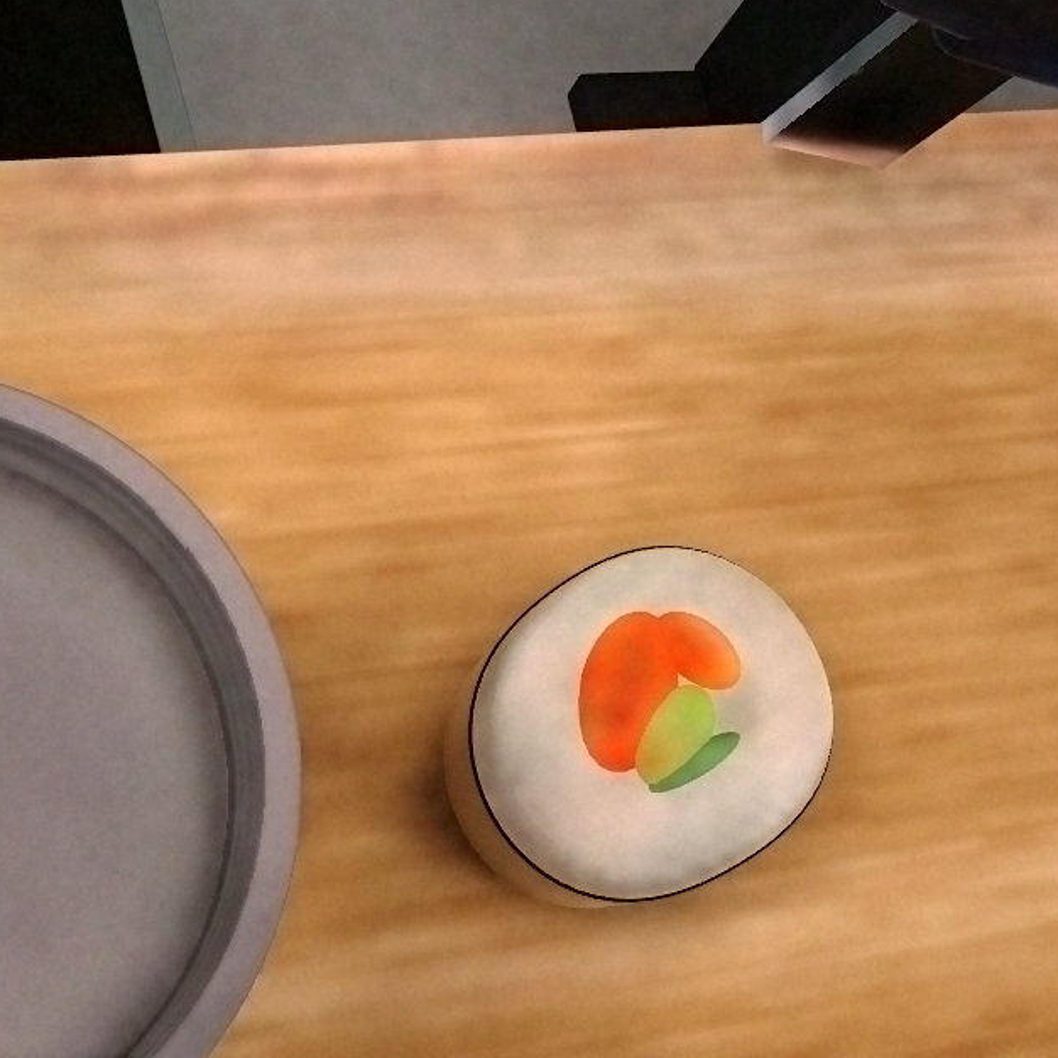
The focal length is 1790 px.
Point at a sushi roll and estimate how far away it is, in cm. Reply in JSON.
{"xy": [698, 722], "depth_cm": 17.6}
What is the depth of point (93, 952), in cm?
14.3
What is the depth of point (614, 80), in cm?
110.1
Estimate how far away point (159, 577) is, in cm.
15.5
